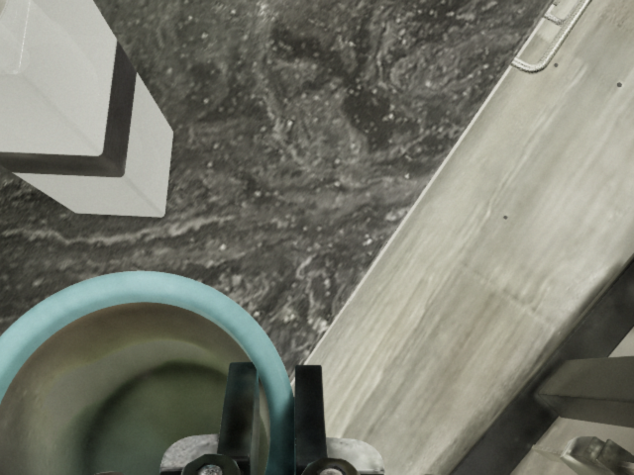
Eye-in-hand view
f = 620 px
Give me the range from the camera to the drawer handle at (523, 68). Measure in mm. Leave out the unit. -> 452
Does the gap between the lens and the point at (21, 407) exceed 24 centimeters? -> no
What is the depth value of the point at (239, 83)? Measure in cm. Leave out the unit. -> 31.3
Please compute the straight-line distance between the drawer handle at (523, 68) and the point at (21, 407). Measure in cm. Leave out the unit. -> 40.4
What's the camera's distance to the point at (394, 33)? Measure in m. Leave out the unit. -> 0.319
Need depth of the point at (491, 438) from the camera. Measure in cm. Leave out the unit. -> 102.5
